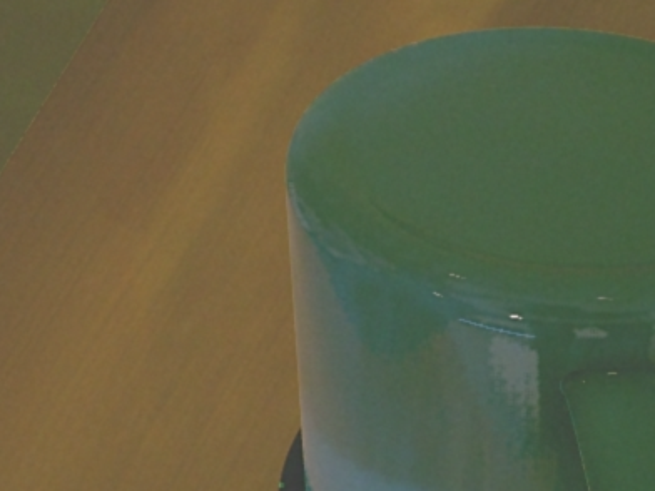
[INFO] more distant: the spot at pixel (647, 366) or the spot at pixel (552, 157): The spot at pixel (552, 157)
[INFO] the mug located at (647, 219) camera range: 0.144 m
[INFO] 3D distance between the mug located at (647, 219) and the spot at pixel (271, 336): 0.136 m
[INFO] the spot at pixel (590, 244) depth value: 0.140 m
